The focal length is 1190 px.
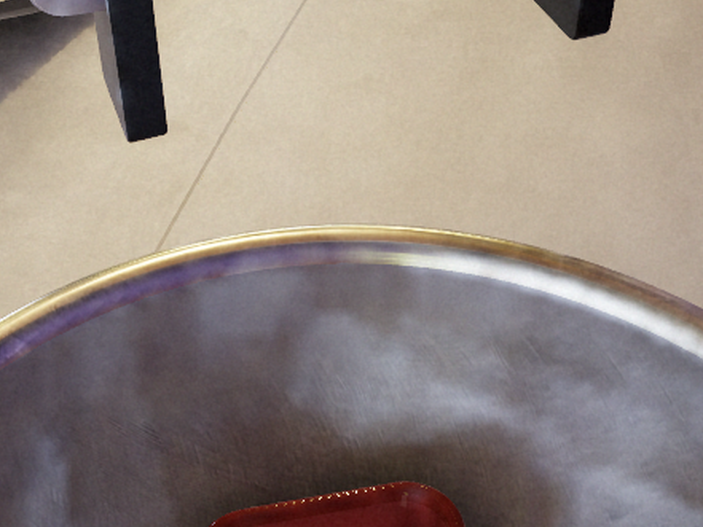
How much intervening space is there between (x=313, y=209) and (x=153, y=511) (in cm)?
12.3

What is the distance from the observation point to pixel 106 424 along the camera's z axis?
23.1cm

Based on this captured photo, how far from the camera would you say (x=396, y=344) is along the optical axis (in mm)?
240

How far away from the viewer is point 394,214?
34.1 cm

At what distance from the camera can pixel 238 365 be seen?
0.238 meters

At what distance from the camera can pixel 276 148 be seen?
35.8cm

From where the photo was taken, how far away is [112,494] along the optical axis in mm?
236

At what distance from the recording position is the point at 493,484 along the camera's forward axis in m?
0.247

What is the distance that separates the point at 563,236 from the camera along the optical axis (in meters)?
0.337

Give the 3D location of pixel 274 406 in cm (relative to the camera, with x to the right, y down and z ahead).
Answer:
(-1.6, 2.9, 24.4)

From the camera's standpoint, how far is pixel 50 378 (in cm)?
21.8

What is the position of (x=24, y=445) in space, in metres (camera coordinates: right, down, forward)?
(-0.061, 0.034, 0.220)

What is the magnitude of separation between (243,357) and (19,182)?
139 millimetres

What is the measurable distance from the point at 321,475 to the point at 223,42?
0.624 ft

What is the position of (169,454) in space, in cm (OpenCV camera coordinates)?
(-3.7, 3.9, 24.0)
